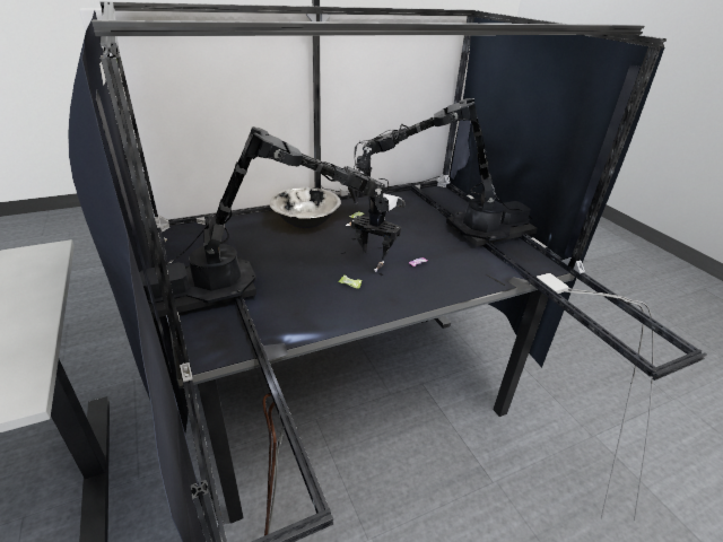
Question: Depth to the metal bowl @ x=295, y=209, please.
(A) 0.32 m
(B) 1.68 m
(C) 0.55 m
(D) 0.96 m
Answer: (B)

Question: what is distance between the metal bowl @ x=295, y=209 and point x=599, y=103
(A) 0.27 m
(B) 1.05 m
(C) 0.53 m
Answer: (B)

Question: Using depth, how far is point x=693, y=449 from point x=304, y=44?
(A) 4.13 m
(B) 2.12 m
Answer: (B)

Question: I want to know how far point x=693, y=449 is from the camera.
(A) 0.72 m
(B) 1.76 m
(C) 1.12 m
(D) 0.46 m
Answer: (B)

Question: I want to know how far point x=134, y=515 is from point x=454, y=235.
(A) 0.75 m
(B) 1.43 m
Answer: (B)

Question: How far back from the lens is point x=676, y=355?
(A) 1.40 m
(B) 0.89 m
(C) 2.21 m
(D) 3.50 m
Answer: (C)

